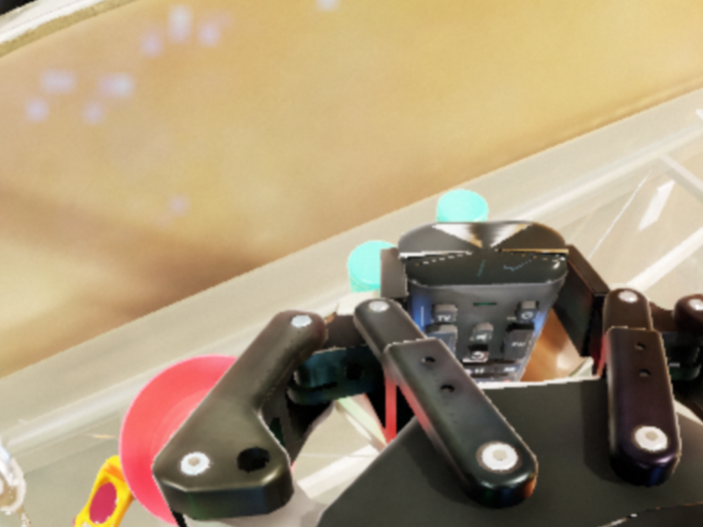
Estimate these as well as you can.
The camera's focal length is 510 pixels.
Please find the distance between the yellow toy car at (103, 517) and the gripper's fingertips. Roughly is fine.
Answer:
30 cm
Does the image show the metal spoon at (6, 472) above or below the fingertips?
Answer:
below
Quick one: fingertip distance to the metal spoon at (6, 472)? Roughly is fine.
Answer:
39 cm
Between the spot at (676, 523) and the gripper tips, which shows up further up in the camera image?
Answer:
the gripper tips
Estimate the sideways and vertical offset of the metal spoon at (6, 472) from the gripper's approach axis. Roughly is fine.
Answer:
33 cm to the left / 20 cm down
